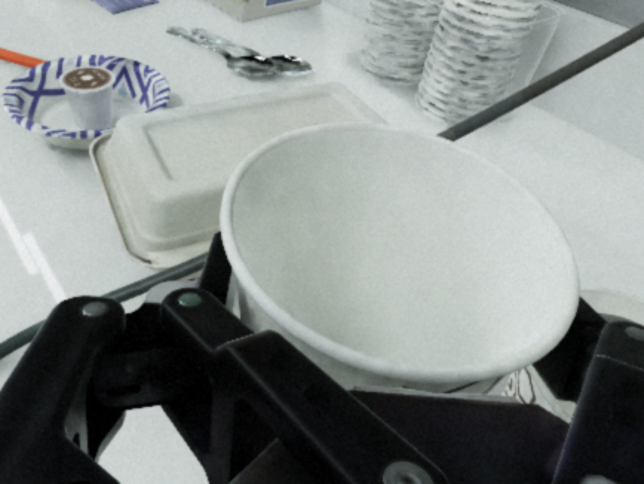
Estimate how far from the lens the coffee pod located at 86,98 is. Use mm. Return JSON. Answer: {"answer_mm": 455}
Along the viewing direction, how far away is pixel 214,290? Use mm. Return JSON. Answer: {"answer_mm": 121}
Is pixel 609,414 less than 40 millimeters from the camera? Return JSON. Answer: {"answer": false}
